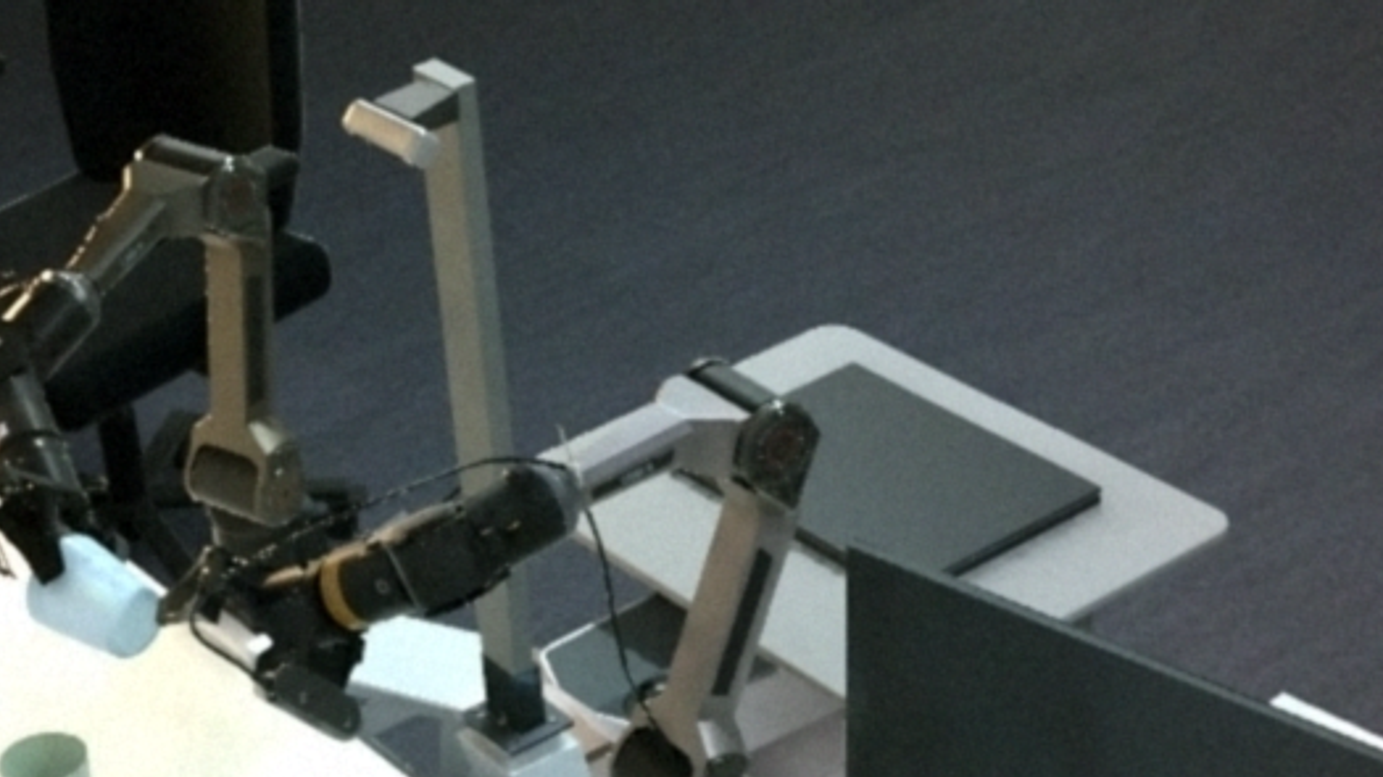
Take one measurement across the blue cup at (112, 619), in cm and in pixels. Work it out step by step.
True size ~ 8.3 cm
Endpoints: (58, 577), (147, 647)
Size in pixels = sqrt((147 - 58)**2 + (647 - 577)**2) = 113 px
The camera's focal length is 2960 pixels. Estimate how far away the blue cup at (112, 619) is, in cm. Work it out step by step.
Depth = focal length * true size / size in pixels = 2960 * 8.3 / 113 = 217.4 cm
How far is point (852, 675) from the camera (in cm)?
195.3
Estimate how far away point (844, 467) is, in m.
2.637
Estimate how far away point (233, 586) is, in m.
2.028
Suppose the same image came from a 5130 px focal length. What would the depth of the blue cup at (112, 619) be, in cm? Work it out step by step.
Depth = focal length * true size / size in pixels = 5130 * 8.3 / 113 = 376.8 cm
